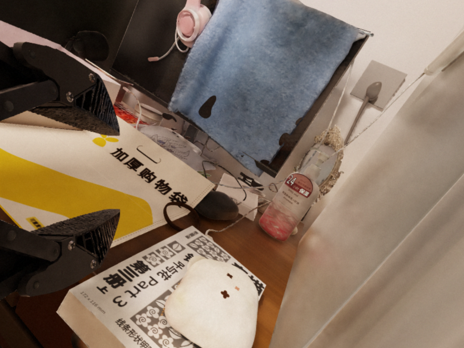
fingers to the dark grey mouse @ (213, 208) how far
Report lengths in inches.
9.5 in.

From fingertips to the white pink pump bottle @ (278, 223), what's the distance in inches?
14.2 in.

What lateral offset do the fingertips have to make up to be aligned with the spot at pixel (108, 255) in inches?
1.3 in left.

aim check on the spot at pixel (181, 224), tolerance 1.4 in
No.

What's the forward offset of the spot at pixel (108, 255) from the fingertips along the tool axis in inches?
1.9 in.

vertical gripper-frame offset to the spot at pixel (108, 255) in inches?
3.3 in down.

